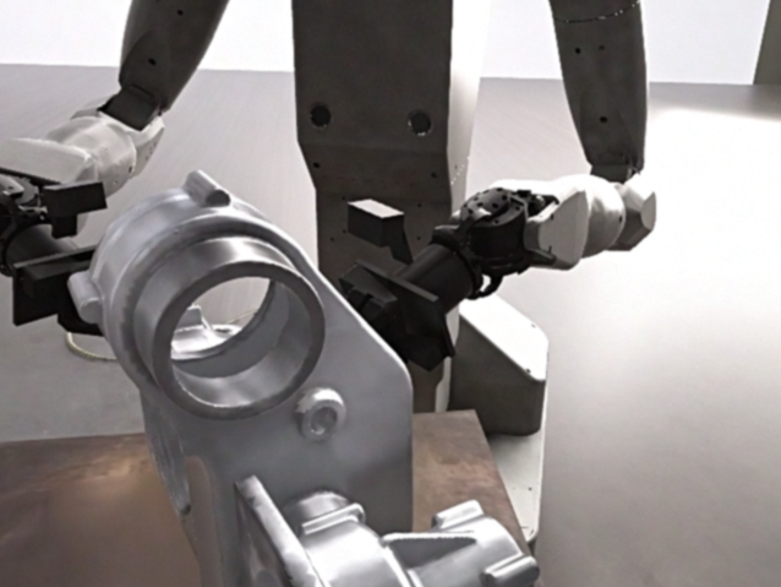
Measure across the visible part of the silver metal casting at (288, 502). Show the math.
Physical size ≈ 18.9 cm
Edges: (196, 558), (412, 428)
Size in the image = √((412 - 196)² + (558 - 428)²) = 252 px
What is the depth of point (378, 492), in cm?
52.1
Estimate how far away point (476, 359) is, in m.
1.207
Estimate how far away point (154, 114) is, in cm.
109.5
